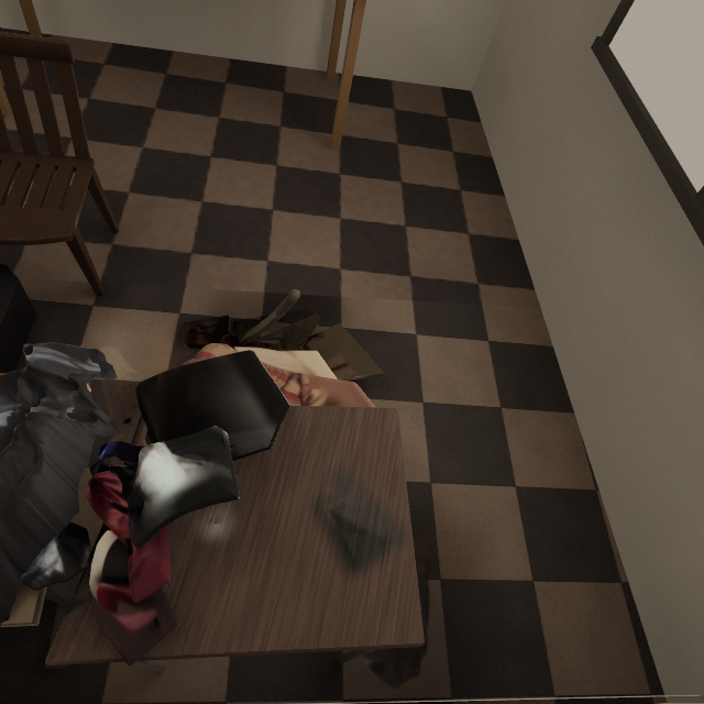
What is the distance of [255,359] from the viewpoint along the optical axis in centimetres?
127.6

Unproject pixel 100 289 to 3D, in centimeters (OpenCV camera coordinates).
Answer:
(-103.4, -25.6, 220.0)

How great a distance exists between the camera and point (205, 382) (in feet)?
3.89

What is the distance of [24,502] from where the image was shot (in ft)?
3.05

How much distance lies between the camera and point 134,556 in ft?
3.05

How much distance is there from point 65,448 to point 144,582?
0.32 meters

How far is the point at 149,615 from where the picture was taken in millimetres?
914

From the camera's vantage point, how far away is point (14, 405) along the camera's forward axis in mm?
1078

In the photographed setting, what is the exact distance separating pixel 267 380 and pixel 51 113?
1.45 metres

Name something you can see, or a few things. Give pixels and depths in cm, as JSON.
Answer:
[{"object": "navy blue strap", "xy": [132, 457], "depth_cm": 107.5}, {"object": "black-and-grey fabric offcut", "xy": [65, 562], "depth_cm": 94.3}, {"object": "brown chair", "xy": [41, 230], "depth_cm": 182.2}, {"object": "black-and-white curved sheet", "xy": [208, 471], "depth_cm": 95.5}]

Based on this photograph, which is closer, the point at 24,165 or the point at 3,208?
the point at 3,208

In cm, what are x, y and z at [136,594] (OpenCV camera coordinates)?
(-35.6, 40.1, 88.5)

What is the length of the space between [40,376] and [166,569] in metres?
0.50

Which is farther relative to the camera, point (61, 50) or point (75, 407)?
point (61, 50)

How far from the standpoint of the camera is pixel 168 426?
1102mm

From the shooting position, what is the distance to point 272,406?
114.3 cm

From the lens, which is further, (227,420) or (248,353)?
(248,353)

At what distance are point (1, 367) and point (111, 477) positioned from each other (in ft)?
3.67
